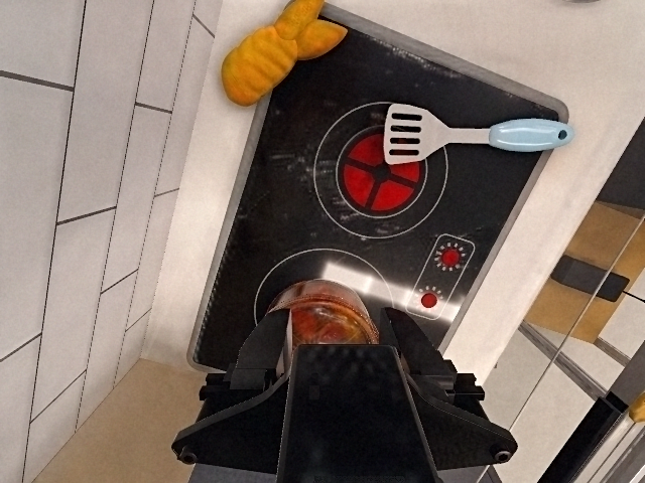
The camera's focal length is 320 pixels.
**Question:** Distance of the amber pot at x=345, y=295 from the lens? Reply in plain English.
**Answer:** It's about 22.3cm away.

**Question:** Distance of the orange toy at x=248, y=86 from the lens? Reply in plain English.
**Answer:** It's about 19.5cm away.

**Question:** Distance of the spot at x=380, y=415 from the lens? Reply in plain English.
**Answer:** It's about 6.7cm away.

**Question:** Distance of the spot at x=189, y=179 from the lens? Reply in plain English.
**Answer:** It's about 22.6cm away.

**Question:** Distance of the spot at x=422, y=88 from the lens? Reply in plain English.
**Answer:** It's about 20.6cm away.

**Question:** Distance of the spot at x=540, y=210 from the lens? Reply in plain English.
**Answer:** It's about 23.3cm away.

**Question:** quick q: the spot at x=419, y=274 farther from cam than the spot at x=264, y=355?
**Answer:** Yes

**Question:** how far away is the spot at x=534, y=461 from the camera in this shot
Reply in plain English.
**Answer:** Its depth is about 98.9cm.

